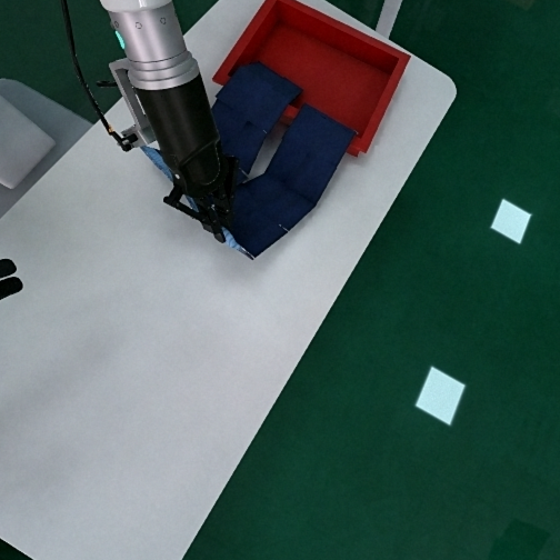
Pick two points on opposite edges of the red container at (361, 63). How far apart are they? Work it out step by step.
Actual size ~ 34.5 cm
Opposite edges: (240, 37), (386, 108)
Apparent size = sqrt((386 - 240)**2 + (108 - 37)**2) = 162 px
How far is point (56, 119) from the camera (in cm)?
122.6
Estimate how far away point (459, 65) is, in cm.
188.0
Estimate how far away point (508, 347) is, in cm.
151.5
